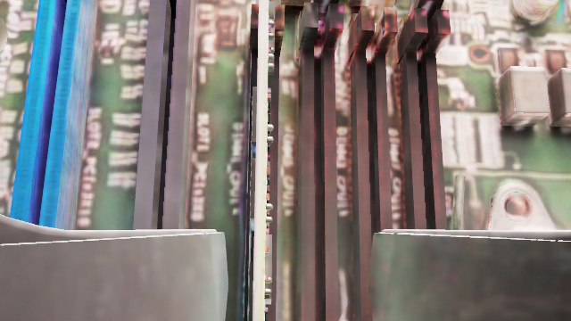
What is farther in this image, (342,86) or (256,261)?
(342,86)

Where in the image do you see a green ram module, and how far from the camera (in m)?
(261, 259), 0.082 m

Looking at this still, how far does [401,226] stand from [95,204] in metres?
0.057

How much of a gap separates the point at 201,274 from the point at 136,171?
0.170ft

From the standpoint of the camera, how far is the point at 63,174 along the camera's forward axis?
108 mm

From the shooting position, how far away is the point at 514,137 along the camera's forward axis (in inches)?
4.99

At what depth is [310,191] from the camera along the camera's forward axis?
114mm

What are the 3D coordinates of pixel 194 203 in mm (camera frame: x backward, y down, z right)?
(-118, 8, -17)

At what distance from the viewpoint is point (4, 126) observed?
0.393ft

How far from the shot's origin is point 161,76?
4.48 inches

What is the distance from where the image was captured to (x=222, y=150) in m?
0.121

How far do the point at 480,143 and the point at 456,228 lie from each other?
21 millimetres

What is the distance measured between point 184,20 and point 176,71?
1.0 centimetres

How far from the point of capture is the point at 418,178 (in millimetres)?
116

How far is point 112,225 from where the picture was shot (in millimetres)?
116

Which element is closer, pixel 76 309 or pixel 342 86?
pixel 76 309

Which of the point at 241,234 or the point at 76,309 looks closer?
the point at 76,309

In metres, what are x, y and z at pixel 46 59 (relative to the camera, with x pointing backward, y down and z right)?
(-0.112, -0.018, -0.043)
